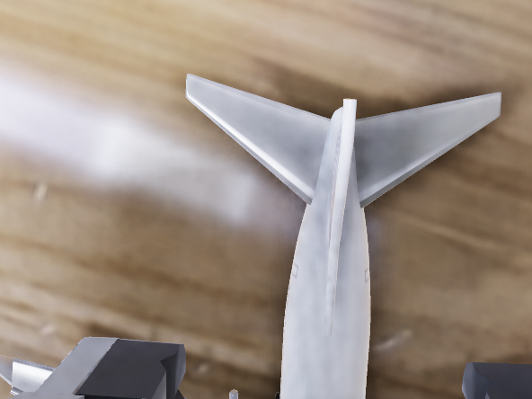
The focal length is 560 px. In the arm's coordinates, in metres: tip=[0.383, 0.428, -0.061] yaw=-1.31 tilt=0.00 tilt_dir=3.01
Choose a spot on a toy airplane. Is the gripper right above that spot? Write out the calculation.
Toy airplane: at (315, 350)
Spot straight below the gripper: (323, 351)
Offset right in the picture ≈ -0.001 m
Offset up in the picture ≈ -0.001 m
Picture right, in the arm's axes = (cos(yaw), sin(yaw)) = (cos(-1.31), sin(-1.31)) = (0.258, -0.966)
Picture up, in the arm's axes = (-sin(yaw), cos(yaw)) = (0.966, 0.258)
Move = offset right × picture right + offset up × picture up = -0.001 × (0.258, -0.966) + (-0.001) × (0.966, 0.258) = (-0.001, 0.001) m
Target = tip + move = (0.383, 0.428) + (-0.001, 0.001) = (0.382, 0.429) m
Distance to move = √((-0.001)² + 0.001²) = 0.001 m
Lined up (within 0.02 m)? 0.001 < 0.02, so yes
